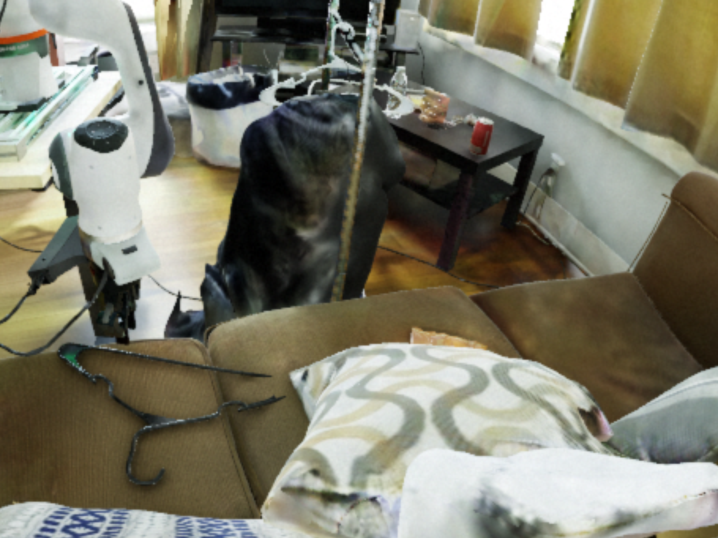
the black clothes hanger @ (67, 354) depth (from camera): 758 millimeters
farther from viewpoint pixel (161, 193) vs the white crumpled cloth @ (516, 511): pixel (161, 193)
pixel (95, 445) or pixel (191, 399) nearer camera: pixel (95, 445)
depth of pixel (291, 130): 1000 millimeters
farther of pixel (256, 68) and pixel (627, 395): pixel (256, 68)
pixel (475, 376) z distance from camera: 572 millimeters
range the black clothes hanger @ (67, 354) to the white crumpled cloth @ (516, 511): 737 millimeters
